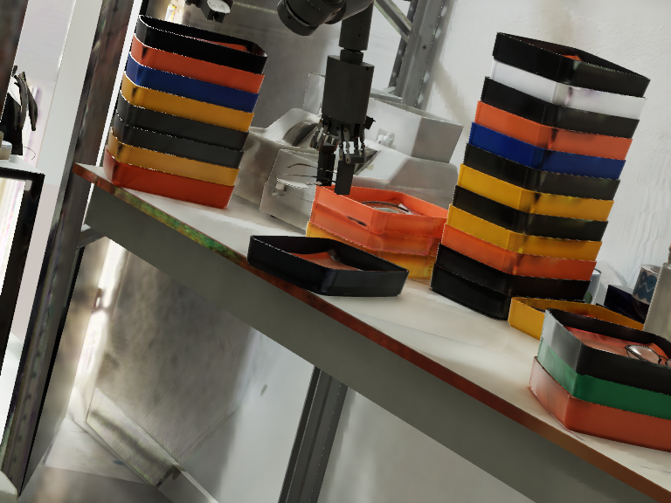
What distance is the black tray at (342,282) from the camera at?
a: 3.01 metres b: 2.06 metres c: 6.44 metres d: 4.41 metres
a
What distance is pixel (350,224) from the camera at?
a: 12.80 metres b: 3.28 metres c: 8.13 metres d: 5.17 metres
b
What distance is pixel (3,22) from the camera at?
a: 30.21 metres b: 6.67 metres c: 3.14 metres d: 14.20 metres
c
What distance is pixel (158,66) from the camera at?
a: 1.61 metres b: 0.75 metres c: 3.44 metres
c
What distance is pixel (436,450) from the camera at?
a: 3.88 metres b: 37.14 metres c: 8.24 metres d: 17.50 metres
a
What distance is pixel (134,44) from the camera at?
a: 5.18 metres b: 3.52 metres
b
